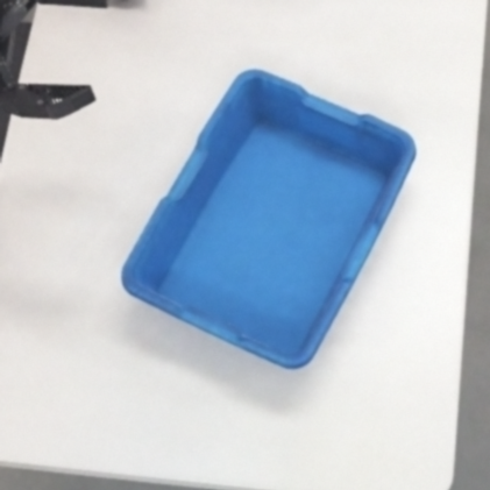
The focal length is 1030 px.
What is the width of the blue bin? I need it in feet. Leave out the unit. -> 0.8
